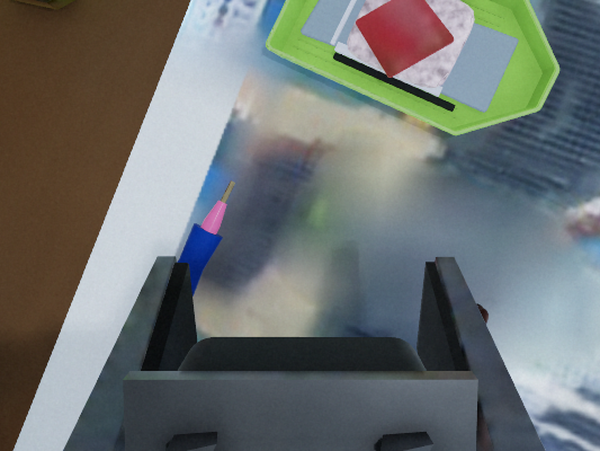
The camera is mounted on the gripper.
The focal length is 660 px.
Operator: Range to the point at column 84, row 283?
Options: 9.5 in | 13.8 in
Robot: 9.5 in
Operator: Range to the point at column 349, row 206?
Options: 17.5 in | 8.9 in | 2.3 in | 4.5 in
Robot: 8.9 in
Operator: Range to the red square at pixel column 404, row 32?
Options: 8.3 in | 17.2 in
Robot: 8.3 in
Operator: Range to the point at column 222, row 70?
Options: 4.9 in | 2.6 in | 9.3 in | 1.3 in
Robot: 9.3 in
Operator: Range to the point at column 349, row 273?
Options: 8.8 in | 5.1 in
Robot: 8.8 in
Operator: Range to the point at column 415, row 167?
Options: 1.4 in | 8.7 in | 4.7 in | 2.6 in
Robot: 8.7 in
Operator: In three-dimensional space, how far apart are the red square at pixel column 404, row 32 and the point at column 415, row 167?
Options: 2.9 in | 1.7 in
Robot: 1.7 in
